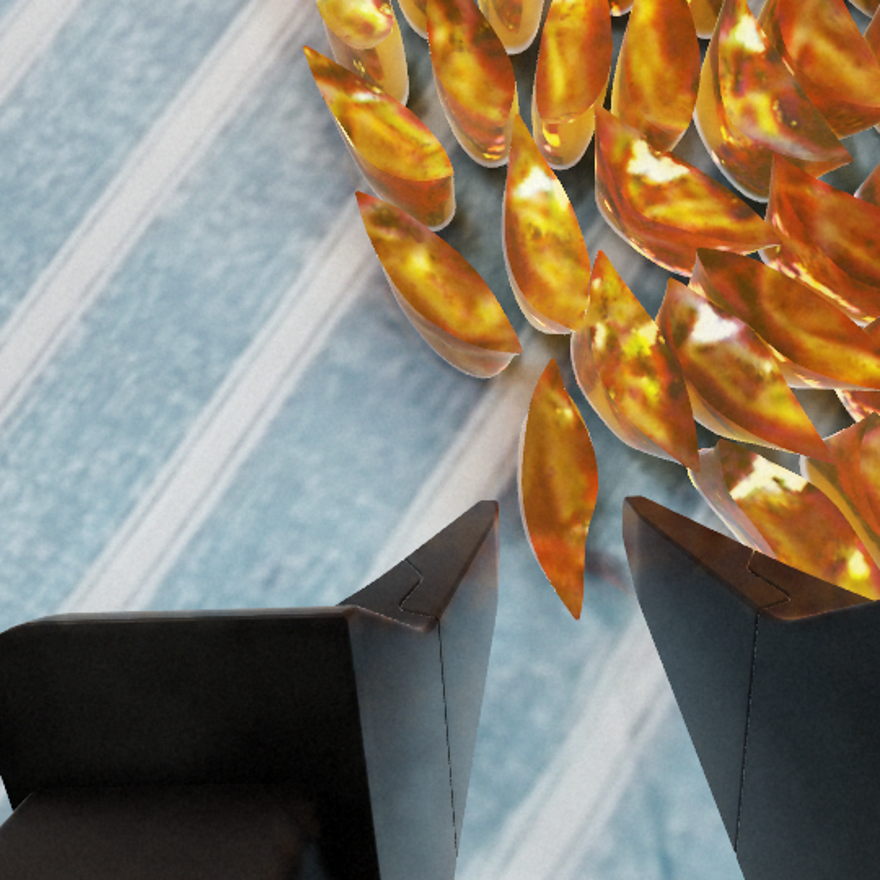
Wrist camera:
The gripper-frame vertical offset from the gripper line to point (176,352) comes out to 28 millimeters up.
According to the wrist camera, the amber boat-shaped shell at (553,525) sits relative to the claw's center line at 11 millimeters down.
To grasp point (176,352), the jaws have to slide left.
Seen from the wrist camera, point (43,375) is offset from the fingertips by 169 millimeters to the left.
Seen from the hand camera, aiming at point (43,375) calls for a shift up.
